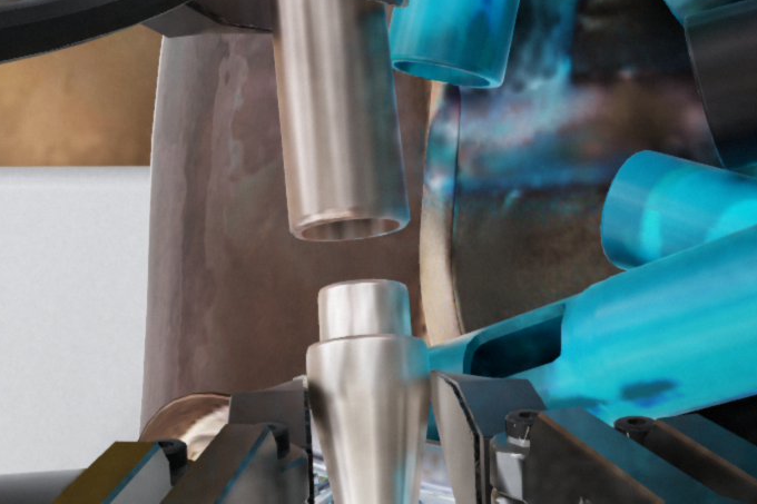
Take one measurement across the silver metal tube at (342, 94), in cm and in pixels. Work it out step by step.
Physical size ≈ 2.1 cm
Opposite edges: (278, 101), (395, 90)
Size in pixels = sqrt((395 - 278)^2 + (101 - 90)^2) = 118 px
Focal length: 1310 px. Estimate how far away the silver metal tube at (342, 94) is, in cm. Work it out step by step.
Depth = focal length * physical size / size in pixels = 1310 * 2.1 / 118 = 23.3 cm
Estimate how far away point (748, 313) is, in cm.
23.4
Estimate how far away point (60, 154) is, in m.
1.123
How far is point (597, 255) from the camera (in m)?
0.312
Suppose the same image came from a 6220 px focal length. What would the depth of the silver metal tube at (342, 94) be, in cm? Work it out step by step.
Depth = focal length * physical size / size in pixels = 6220 * 2.1 / 118 = 110.7 cm
